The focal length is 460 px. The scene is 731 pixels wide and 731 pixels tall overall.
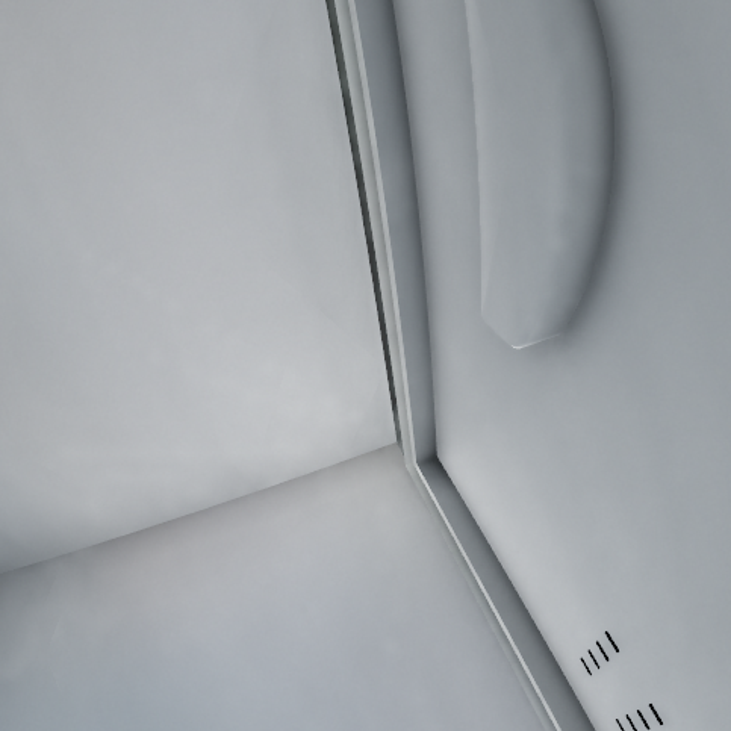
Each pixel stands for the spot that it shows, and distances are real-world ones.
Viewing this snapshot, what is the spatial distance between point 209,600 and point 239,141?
26.3cm

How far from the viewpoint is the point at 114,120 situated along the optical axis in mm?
164

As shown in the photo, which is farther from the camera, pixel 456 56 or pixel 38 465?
pixel 38 465

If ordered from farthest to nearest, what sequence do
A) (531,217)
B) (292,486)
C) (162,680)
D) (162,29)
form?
1. (292,486)
2. (162,680)
3. (162,29)
4. (531,217)

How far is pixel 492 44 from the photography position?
8.5cm

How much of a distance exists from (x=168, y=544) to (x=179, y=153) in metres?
0.255

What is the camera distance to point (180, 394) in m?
0.256

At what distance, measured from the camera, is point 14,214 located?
167 millimetres

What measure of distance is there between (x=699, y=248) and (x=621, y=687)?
0.163 m

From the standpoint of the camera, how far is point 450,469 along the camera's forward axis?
289mm

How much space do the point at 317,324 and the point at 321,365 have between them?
2.9 cm

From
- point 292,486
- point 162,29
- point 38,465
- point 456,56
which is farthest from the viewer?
point 292,486

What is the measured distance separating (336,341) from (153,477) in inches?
6.05

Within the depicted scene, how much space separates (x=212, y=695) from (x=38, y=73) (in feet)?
1.071

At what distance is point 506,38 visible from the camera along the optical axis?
0.080m

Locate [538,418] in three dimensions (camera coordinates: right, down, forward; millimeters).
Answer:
(61, 18, 156)

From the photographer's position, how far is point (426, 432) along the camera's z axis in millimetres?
292

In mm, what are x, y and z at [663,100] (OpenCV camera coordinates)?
(55, -51, 64)

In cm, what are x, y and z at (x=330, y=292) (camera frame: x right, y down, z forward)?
(-1.9, -4.0, 25.3)

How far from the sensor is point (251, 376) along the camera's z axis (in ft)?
0.874

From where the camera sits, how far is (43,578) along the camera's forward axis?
0.276 metres

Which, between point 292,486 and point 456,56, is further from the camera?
point 292,486
